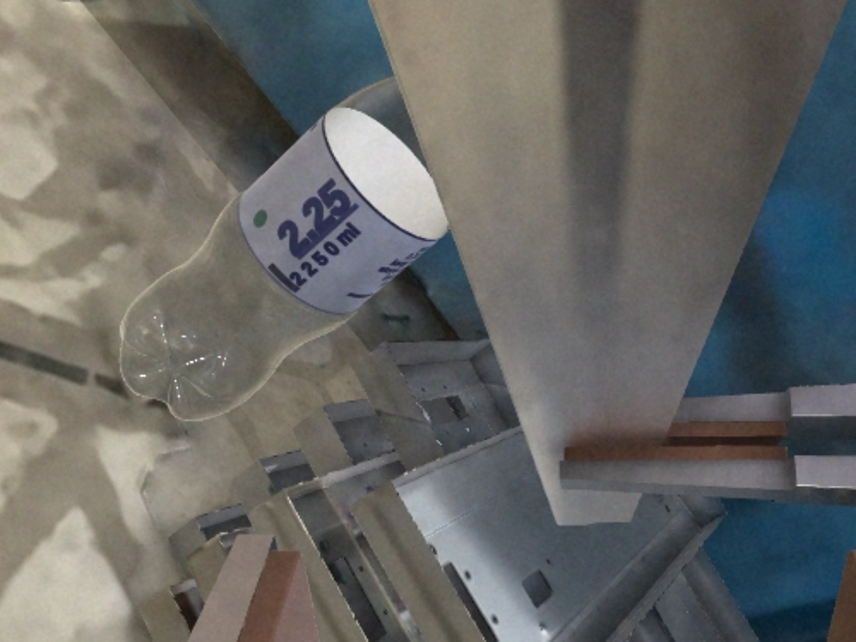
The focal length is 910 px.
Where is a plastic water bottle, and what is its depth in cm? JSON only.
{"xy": [322, 197], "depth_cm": 54.3}
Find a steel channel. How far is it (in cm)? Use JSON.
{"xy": [507, 519], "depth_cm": 53.2}
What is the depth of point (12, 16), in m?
0.779
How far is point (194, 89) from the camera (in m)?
0.937
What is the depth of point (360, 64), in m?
0.786
